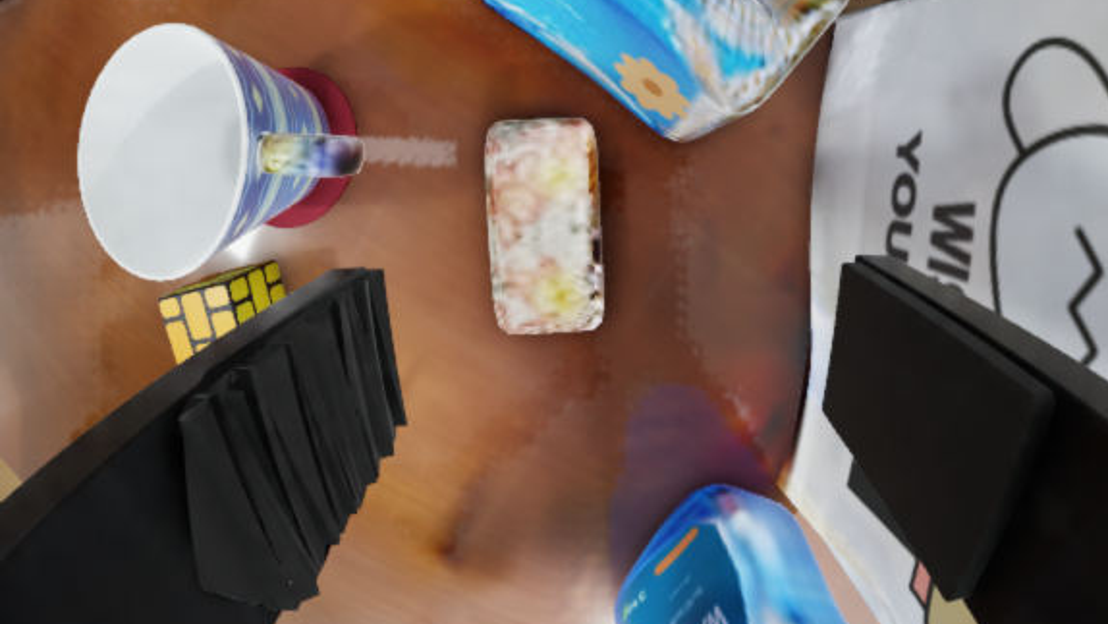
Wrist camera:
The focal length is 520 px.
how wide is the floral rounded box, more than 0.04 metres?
yes
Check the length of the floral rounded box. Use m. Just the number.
0.102
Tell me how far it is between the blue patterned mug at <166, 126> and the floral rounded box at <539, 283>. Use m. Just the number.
0.203
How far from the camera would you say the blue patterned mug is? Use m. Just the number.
0.167
